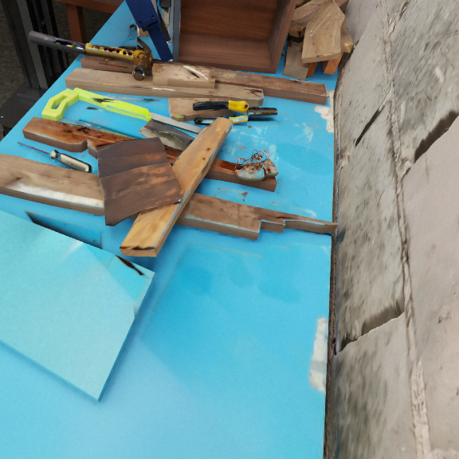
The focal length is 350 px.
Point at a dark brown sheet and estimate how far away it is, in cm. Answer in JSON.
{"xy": [137, 176], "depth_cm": 65.2}
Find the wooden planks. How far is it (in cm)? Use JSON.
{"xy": [89, 80], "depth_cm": 86.0}
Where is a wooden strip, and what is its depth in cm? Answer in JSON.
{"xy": [63, 184], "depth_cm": 65.9}
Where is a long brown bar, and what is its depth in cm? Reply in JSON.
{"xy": [195, 163], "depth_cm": 67.7}
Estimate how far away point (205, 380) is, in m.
0.483
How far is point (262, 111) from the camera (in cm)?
84.9
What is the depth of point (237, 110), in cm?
84.2
